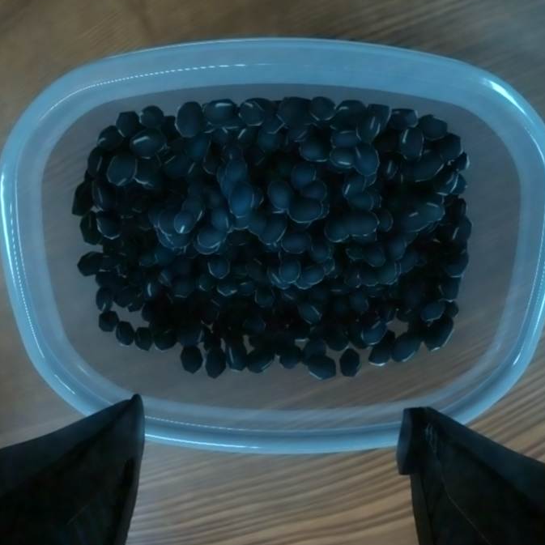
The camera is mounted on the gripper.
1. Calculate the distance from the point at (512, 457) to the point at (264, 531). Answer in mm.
258
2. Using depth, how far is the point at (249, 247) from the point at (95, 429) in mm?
105
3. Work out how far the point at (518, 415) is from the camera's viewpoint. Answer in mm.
222
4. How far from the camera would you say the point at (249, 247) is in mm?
165
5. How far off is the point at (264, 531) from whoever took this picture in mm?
262
